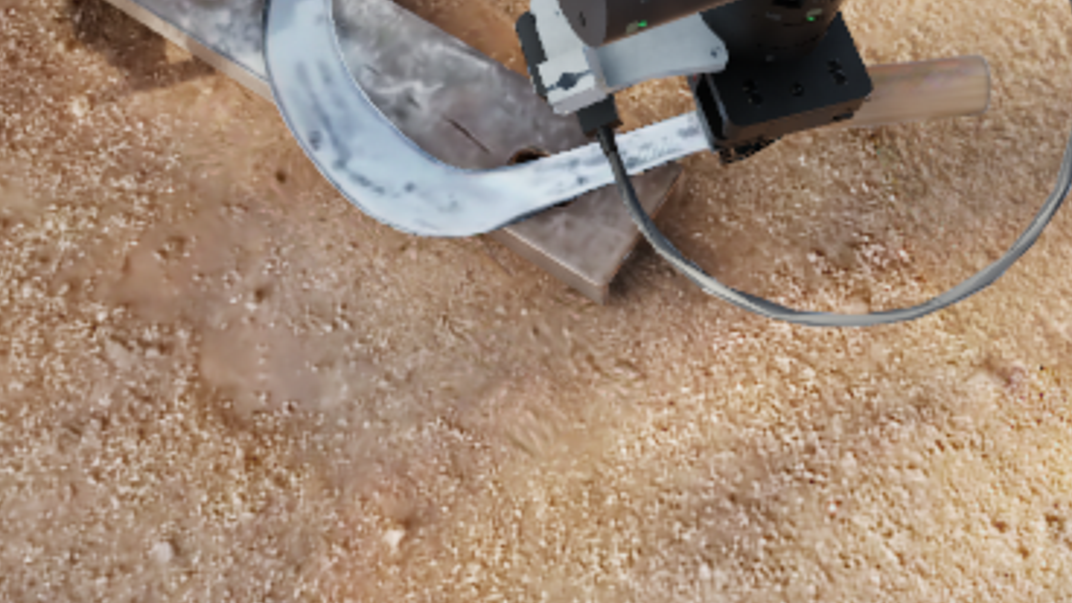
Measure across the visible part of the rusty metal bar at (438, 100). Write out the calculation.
Physical span ~ 5.9 cm
Edges: (415, 142), (469, 46)
Apparent span = sqrt((469 - 415)**2 + (142 - 46)**2) = 110 px
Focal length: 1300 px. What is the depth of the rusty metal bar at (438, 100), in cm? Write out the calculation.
Distance = focal length * physical span / apparent span = 1300 * 5.9 / 110 = 69.7 cm
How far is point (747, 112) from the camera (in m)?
0.526
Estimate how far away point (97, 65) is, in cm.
73.4
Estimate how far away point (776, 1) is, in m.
0.494
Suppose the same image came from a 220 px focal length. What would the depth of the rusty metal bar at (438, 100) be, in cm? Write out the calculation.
Distance = focal length * physical span / apparent span = 220 * 5.9 / 110 = 11.8 cm
